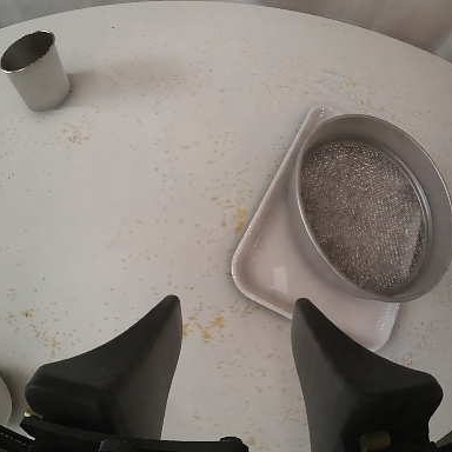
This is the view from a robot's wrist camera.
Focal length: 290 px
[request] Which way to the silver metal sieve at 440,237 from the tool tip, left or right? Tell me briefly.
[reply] Right, that's it.
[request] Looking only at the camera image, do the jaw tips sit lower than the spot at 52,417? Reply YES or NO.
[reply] NO.
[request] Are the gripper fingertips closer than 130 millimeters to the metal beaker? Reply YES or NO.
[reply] NO
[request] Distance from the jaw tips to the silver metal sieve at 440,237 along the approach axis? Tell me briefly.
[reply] 168 millimeters more.
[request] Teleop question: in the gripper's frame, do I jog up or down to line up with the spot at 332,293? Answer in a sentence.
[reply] The gripper should go down.
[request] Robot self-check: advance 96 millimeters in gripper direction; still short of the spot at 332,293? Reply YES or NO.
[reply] YES
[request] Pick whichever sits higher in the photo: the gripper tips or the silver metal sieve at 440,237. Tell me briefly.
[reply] The silver metal sieve at 440,237 is higher in the photo.
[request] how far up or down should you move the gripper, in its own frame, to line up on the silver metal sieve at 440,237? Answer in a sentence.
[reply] You'd move 29 millimeters down.
